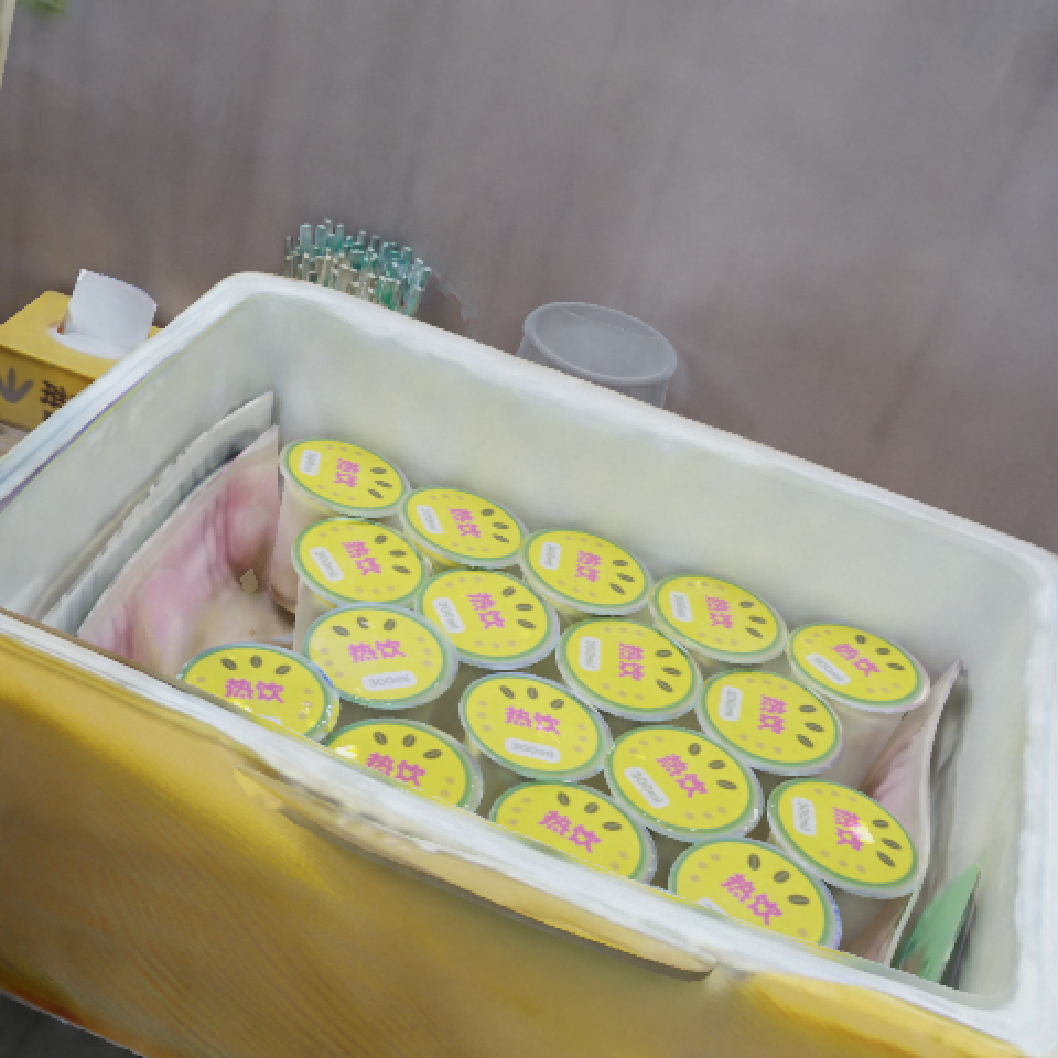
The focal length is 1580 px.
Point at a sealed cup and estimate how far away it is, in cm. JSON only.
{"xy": [838, 843], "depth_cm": 88.2}
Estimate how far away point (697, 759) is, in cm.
92.0
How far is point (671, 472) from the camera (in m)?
1.040
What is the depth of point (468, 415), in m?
1.073
